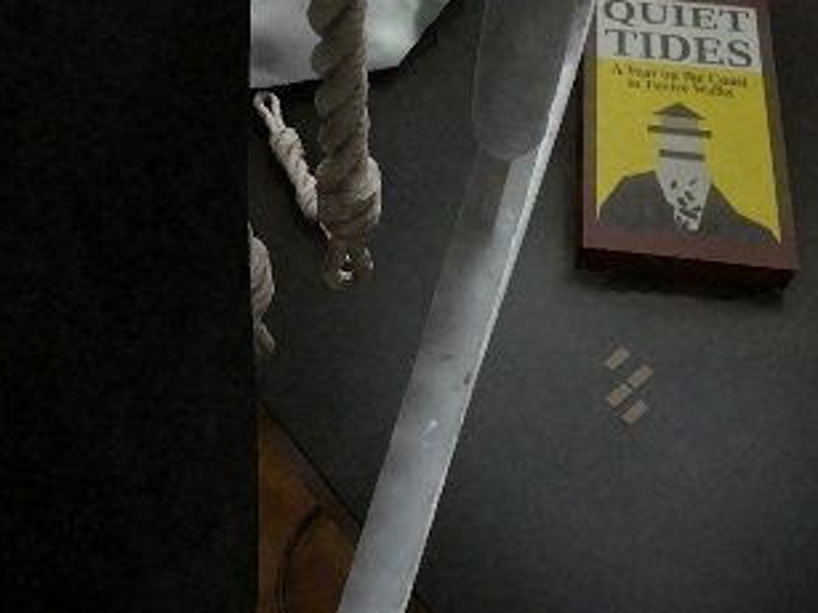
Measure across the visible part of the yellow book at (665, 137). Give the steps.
Real span: about 10.8 cm
Opposite edges: (575, 136), (783, 139)
Span in the image = sqrt((783 - 575)^2 + (139 - 136)^2) = 208 px
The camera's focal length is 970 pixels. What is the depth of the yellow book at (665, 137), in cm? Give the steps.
Distance from the camera = focal length * real span / span in the image = 970 * 10.8 / 208 = 50.4 cm
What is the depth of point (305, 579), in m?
0.87
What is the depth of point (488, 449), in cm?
44.4
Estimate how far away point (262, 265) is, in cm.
21.2
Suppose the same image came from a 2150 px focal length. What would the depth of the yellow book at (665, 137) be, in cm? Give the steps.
Distance from the camera = focal length * real span / span in the image = 2150 * 10.8 / 208 = 111.6 cm
